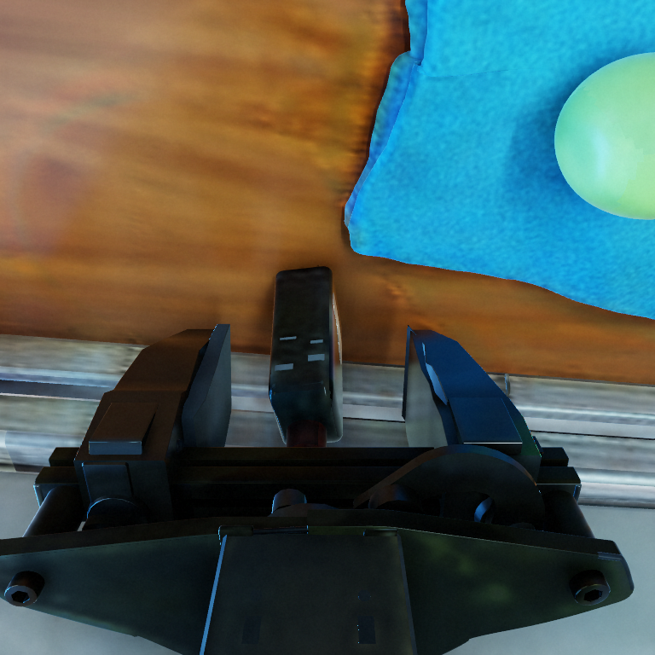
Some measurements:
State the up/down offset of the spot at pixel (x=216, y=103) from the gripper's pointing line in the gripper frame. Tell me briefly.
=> Estimate: 6.2 centimeters up.
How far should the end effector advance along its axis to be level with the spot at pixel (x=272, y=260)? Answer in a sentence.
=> I'd say 2.1 centimeters.
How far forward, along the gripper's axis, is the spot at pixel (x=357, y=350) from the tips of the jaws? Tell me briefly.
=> 3.1 centimeters forward.
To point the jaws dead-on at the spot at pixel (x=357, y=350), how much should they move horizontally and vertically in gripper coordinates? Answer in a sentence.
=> It's 1.2 centimeters right and 1.3 centimeters down.
